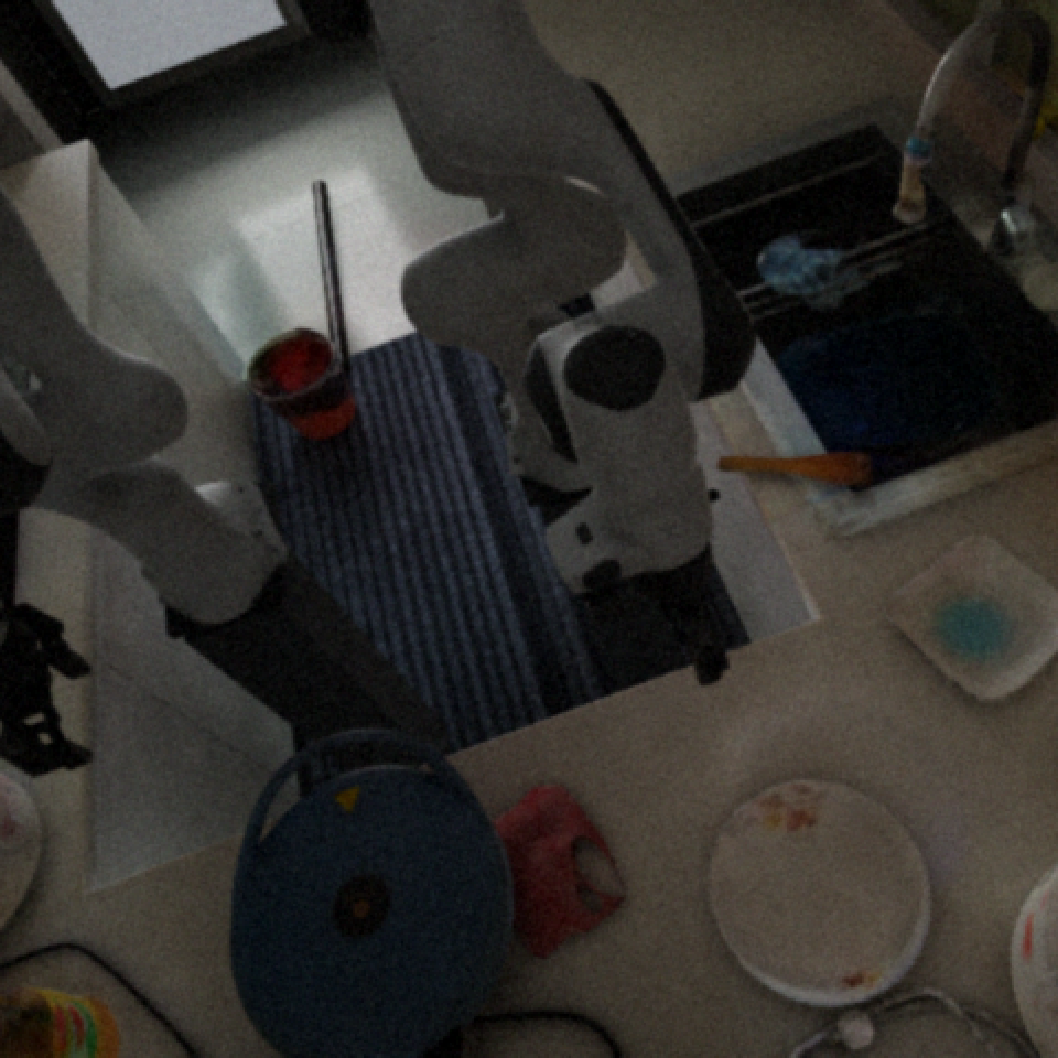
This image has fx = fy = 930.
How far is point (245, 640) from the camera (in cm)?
130.5
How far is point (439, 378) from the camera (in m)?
2.569
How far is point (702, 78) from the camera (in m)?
1.710
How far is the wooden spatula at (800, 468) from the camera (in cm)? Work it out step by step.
Physical size ~ 19.5 cm
Edge pixels: (716, 468), (870, 468)
Size in pixels = 870 - 716 = 154 px
Depth = focal length * physical size / size in pixels = 930 * 19.5 / 154 = 117.8 cm
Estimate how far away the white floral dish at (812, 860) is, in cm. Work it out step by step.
Physical size ~ 20.8 cm
Edge pixels: (745, 968), (894, 818)
Size in pixels = sqrt((894 - 745)**2 + (968 - 818)**2) = 211 px
Depth = focal length * physical size / size in pixels = 930 * 20.8 / 211 = 91.7 cm
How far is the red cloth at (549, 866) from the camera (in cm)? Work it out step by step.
Physical size ~ 15.3 cm
Edge pixels: (513, 806), (588, 930)
Size in pixels = sqrt((588 - 513)**2 + (930 - 806)**2) = 145 px
Depth = focal length * physical size / size in pixels = 930 * 15.3 / 145 = 98.1 cm
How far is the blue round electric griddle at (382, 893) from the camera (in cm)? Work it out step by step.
Physical size ~ 30.0 cm
Edge pixels: (231, 893), (513, 893)
Size in pixels = 513 - 231 = 282 px
Depth = focal length * physical size / size in pixels = 930 * 30.0 / 282 = 98.9 cm
